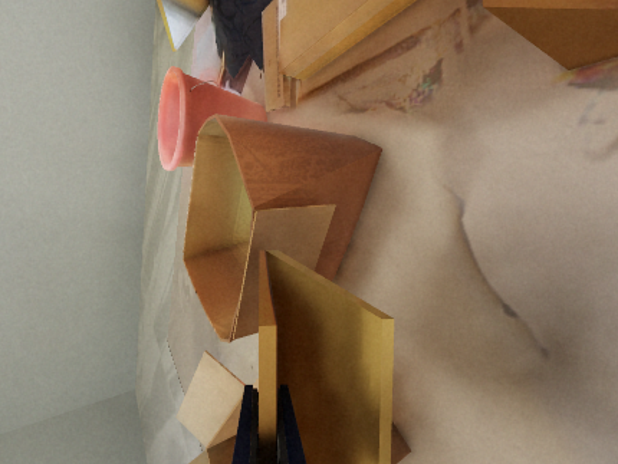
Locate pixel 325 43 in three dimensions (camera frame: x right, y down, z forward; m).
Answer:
(0.029, -0.383, 0.529)

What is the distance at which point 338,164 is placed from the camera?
437 mm

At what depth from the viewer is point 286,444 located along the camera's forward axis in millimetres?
102

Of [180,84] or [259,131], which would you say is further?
[180,84]

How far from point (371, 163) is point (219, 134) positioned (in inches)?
11.89

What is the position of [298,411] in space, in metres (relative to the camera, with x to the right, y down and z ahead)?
(-0.012, 0.125, 0.216)

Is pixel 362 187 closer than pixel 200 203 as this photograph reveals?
Yes

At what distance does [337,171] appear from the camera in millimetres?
433

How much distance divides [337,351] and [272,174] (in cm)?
24.6

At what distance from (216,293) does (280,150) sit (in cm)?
34.5

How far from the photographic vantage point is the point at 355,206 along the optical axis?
1.785ft

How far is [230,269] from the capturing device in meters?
0.637

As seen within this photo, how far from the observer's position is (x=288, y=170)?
369 mm

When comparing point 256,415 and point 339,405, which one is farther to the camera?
point 339,405

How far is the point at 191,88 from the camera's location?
59.9 centimetres

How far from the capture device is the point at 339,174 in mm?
444

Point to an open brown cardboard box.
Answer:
(298, 181)

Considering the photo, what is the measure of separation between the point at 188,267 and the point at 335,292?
53.2cm
